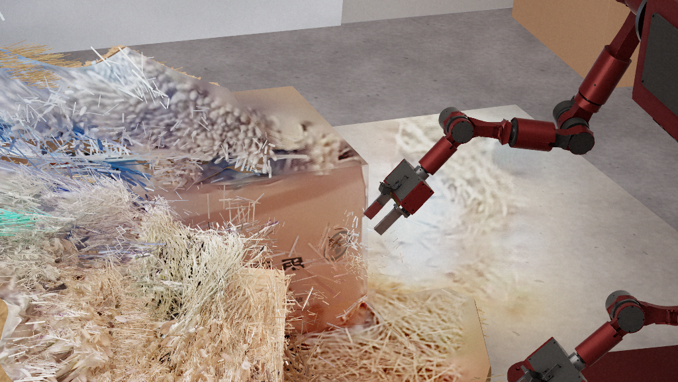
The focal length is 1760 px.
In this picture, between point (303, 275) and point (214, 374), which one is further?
point (303, 275)

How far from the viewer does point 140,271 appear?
396.2 centimetres

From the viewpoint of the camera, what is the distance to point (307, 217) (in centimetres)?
477.7

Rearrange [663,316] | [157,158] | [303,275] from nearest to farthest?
[663,316] → [157,158] → [303,275]

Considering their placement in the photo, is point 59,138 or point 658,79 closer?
point 658,79

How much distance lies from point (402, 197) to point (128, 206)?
2.169 feet

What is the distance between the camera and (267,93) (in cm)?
511.6

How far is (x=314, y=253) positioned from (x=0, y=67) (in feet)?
3.309

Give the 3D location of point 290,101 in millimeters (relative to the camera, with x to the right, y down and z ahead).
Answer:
(-141, -260, 5081)

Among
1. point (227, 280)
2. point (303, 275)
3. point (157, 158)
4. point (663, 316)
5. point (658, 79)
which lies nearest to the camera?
point (663, 316)

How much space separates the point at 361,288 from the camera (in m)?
5.091

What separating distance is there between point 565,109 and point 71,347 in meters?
1.405

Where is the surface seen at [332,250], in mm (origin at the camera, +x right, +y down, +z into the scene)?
(-19, 166, 4910)

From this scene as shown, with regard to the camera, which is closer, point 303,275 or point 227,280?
point 227,280

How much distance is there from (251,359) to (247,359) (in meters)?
0.014

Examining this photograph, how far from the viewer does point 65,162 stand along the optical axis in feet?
14.715

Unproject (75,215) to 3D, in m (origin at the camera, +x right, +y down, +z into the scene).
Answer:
(-0.594, 0.056, 3.965)

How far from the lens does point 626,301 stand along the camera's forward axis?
3.409 meters

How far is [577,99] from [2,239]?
1.413 meters

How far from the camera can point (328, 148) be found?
480.6 cm

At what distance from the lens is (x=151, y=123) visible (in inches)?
181.69

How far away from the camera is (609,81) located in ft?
13.493

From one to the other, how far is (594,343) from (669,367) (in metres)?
0.941
